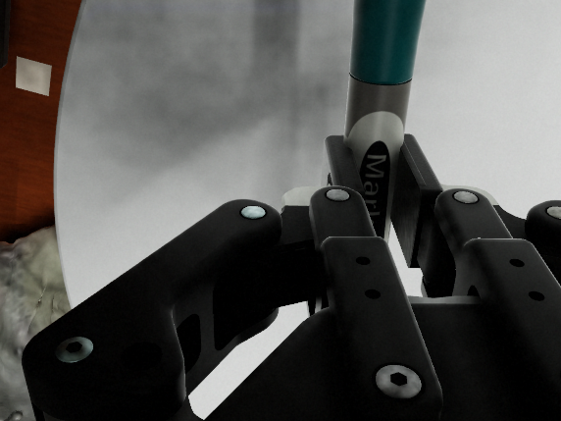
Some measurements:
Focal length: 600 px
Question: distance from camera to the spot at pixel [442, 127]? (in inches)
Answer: 9.7 inches

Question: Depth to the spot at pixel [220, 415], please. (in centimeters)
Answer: 8.1 centimeters

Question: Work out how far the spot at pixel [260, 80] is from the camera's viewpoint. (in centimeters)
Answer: 23.4 centimeters

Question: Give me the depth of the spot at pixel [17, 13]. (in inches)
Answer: 36.2 inches

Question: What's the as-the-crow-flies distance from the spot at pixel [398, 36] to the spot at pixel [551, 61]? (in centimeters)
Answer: 12.4 centimeters

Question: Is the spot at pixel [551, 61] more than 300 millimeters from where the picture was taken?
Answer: No

